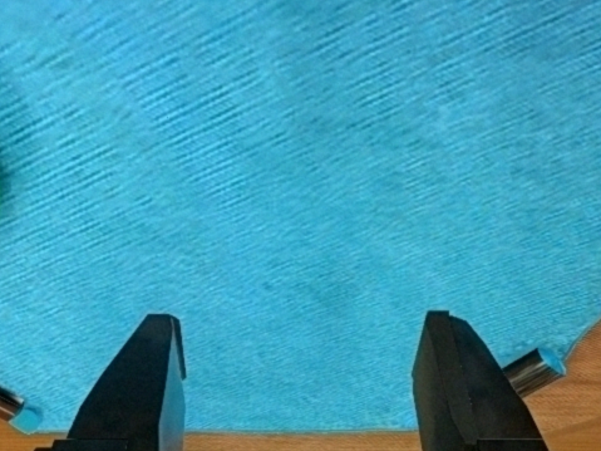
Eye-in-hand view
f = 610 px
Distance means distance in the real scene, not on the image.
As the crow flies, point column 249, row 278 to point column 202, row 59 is 8.2 cm.
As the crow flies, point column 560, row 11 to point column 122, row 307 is 17.5 cm.
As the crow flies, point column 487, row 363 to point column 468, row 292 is 11.0 cm.
